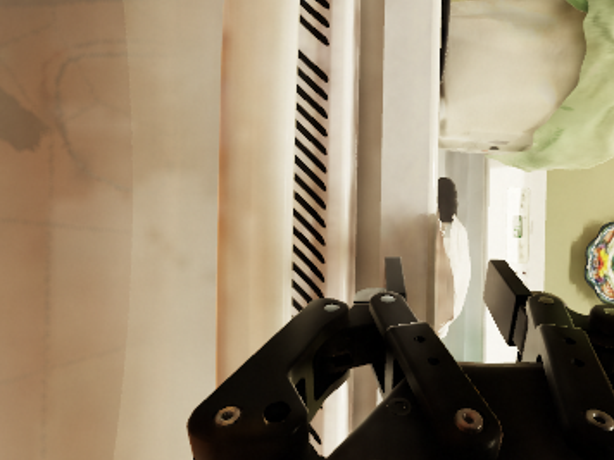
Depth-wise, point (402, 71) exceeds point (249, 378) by 0.13m.
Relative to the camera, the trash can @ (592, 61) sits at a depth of 0.32m.
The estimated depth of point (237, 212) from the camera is 0.18m.
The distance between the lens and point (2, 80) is 0.30m.
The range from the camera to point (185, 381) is 0.24m.
